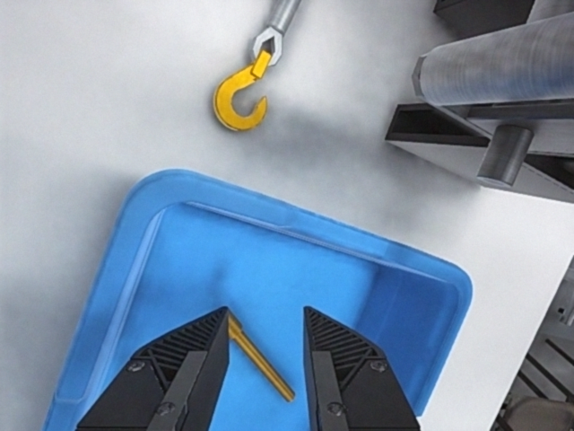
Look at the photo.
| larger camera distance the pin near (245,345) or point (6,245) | pin near (245,345) |
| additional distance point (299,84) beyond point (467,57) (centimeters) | 12.1 |
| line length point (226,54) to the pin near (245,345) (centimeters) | 20.4 |
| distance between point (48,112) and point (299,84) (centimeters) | 15.4 |
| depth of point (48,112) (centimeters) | 19.6 |
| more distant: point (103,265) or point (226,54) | point (226,54) |
